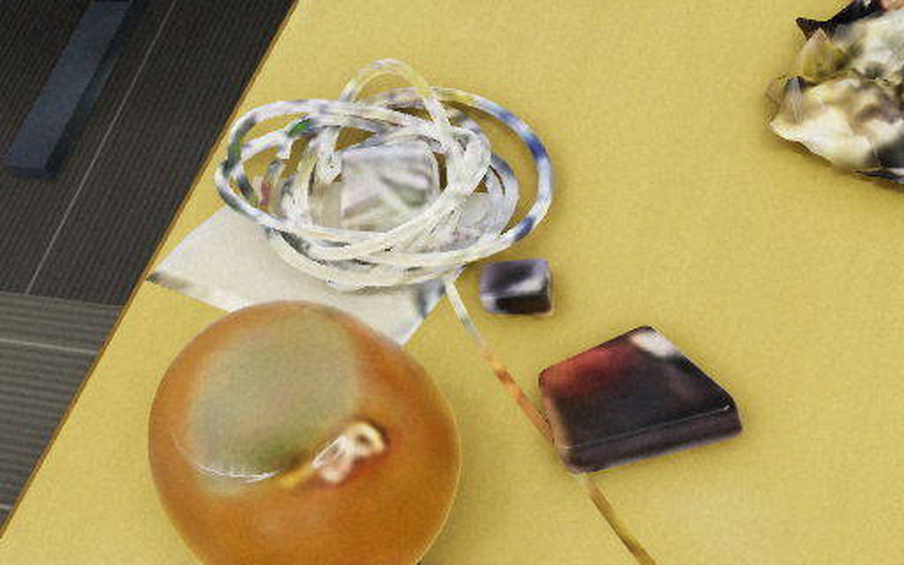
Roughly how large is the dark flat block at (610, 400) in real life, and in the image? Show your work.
True size: about 6.2 cm
Edges: (547, 417), (709, 376)
Size in pixels = sqrt((709 - 547)^2 + (417 - 376)^2) = 167 px
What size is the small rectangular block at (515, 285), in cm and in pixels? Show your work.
True size: about 3.0 cm
Edges: (480, 284), (552, 288)
Size in pixels = sqrt((552 - 480)^2 + (288 - 284)^2) = 72 px
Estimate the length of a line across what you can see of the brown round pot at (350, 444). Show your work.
True size: about 10.8 cm
Edges: (148, 431), (458, 431)
Size in pixels = 458 - 148 = 310 px
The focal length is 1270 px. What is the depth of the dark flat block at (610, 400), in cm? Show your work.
Depth = focal length * true size / size in pixels = 1270 * 6.2 / 167 = 47.1 cm
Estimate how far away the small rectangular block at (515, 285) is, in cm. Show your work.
Depth = focal length * true size / size in pixels = 1270 * 3.0 / 72 = 52.9 cm
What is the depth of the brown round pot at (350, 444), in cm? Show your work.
Depth = focal length * true size / size in pixels = 1270 * 10.8 / 310 = 44.2 cm
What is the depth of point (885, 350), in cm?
47.4
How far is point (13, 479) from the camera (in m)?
1.473
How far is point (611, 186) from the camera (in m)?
0.546
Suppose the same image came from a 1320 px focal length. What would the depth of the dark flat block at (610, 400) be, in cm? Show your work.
Depth = focal length * true size / size in pixels = 1320 * 6.2 / 167 = 49.0 cm
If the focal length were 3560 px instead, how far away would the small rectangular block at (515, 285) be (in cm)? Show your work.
Depth = focal length * true size / size in pixels = 3560 * 3.0 / 72 = 148.3 cm
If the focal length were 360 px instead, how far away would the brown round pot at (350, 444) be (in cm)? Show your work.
Depth = focal length * true size / size in pixels = 360 * 10.8 / 310 = 12.5 cm
